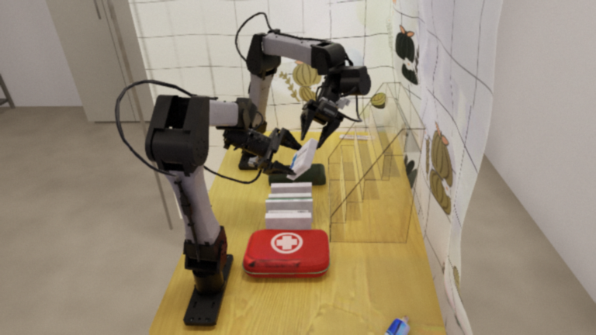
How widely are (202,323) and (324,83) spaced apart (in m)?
0.651

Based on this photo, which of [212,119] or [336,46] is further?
[336,46]

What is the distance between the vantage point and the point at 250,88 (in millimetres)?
1215

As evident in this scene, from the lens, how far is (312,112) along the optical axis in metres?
0.954

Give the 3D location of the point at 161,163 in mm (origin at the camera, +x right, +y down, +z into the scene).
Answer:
(-240, -8, 665)

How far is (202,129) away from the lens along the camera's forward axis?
667mm

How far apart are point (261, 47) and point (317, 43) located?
0.596 ft

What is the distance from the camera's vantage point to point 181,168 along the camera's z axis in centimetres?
67.9

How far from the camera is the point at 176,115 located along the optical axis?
27.24 inches

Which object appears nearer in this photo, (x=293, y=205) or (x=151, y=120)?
(x=151, y=120)

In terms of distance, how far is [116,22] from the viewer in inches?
62.81

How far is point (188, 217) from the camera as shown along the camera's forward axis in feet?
2.392

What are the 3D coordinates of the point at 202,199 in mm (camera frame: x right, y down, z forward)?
(-186, 63, 738)

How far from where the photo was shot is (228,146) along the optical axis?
0.943 m

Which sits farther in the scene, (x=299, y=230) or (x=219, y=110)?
(x=299, y=230)

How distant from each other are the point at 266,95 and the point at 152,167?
0.696 metres

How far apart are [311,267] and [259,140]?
33.3 centimetres

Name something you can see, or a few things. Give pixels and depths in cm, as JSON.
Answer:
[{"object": "clear tiered acrylic rack", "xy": [366, 197], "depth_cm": 92.3}]
